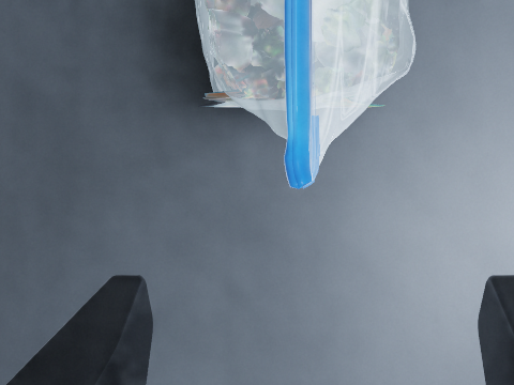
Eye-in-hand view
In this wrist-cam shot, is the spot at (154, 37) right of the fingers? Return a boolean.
false
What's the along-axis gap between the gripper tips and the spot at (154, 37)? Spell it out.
eighteen centimetres
